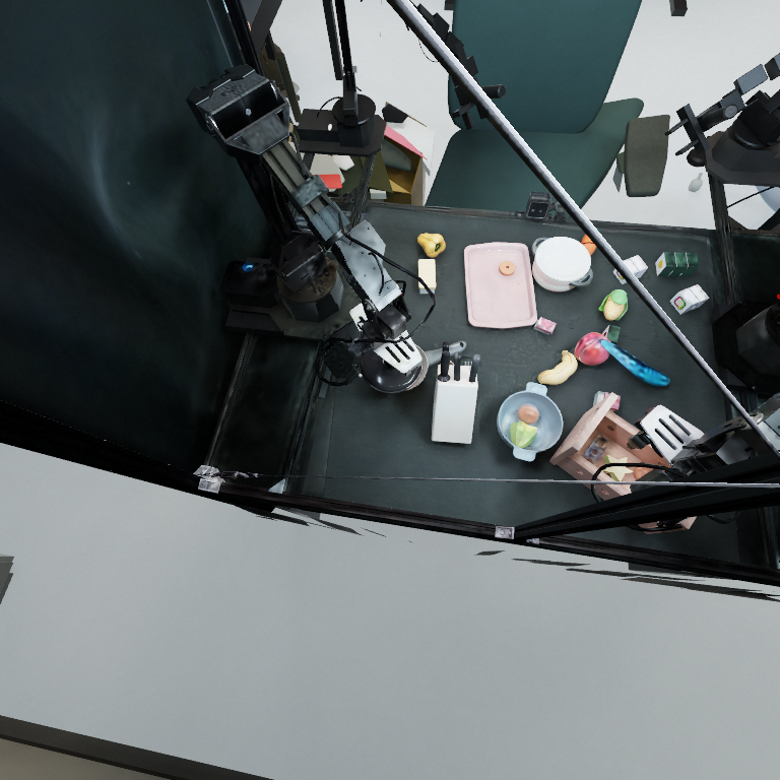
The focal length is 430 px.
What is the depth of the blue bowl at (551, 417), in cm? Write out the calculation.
Actual span ≈ 12.2 cm
Edge pixels: (510, 395), (549, 448)
Span in the image = sqrt((549 - 510)^2 + (448 - 395)^2) = 66 px
Depth = focal length * actual span / span in the image = 430 * 12.2 / 66 = 79.5 cm
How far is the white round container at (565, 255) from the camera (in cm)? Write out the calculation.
Actual span ≈ 11.6 cm
Edge pixels: (535, 258), (590, 258)
Span in the image = 590 - 535 = 55 px
Depth = focal length * actual span / span in the image = 430 * 11.6 / 55 = 90.7 cm
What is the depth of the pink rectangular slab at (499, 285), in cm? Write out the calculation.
Actual span ≈ 15.0 cm
Edge pixels: (466, 288), (533, 282)
Span in the image = sqrt((533 - 466)^2 + (288 - 282)^2) = 67 px
Depth = focal length * actual span / span in the image = 430 * 15.0 / 67 = 96.3 cm
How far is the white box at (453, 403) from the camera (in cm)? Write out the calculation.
Actual span ≈ 7.4 cm
Edge pixels: (433, 402), (475, 405)
Span in the image = sqrt((475 - 433)^2 + (405 - 402)^2) = 42 px
Depth = focal length * actual span / span in the image = 430 * 7.4 / 42 = 75.8 cm
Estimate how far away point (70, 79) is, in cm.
48.1
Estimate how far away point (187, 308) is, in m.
0.766
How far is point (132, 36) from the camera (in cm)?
56.1
